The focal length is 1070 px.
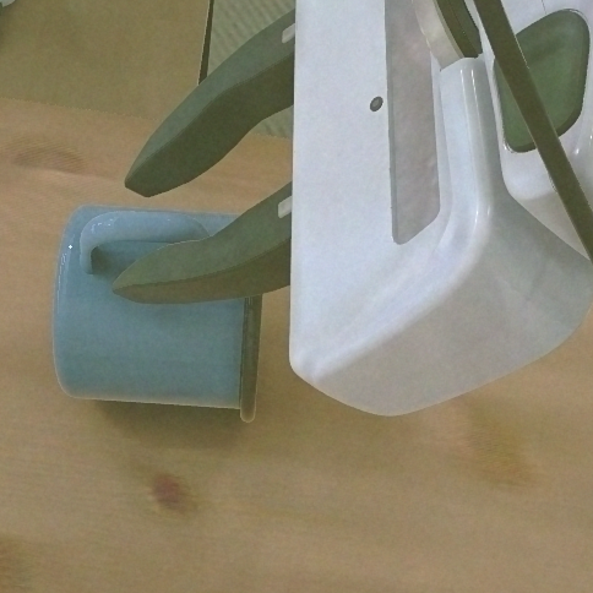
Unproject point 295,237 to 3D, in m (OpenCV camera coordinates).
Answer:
(0.000, -0.017, 0.306)

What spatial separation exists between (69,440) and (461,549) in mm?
173

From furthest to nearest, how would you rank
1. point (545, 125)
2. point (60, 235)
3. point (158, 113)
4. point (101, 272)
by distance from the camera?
point (158, 113), point (60, 235), point (101, 272), point (545, 125)

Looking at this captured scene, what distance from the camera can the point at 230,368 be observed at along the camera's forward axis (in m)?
0.414

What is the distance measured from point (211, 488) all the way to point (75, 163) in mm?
185

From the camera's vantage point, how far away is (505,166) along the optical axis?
0.783ft

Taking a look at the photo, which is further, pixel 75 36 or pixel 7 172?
pixel 75 36

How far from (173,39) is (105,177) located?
0.992 ft

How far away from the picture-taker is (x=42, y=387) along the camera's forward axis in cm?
46.7

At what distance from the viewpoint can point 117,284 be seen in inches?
15.15

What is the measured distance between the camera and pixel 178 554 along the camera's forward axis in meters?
0.435

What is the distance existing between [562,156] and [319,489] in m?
0.269

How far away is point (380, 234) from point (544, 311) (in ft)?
0.151

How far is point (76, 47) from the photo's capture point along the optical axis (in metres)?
0.791

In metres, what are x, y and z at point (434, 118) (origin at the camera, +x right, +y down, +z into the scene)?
(0.036, -0.047, 0.286)

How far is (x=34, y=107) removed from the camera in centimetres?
55.1

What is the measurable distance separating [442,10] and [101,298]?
18.5 cm

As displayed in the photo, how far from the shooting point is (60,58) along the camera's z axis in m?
0.784

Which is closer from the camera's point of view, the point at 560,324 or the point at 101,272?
the point at 560,324

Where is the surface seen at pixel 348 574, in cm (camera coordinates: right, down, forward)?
(2.1, 11.4, 44.1)

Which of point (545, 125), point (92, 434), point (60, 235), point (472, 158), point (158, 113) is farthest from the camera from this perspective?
point (158, 113)

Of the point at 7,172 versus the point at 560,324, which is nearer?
the point at 560,324

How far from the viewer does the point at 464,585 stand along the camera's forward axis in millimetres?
445
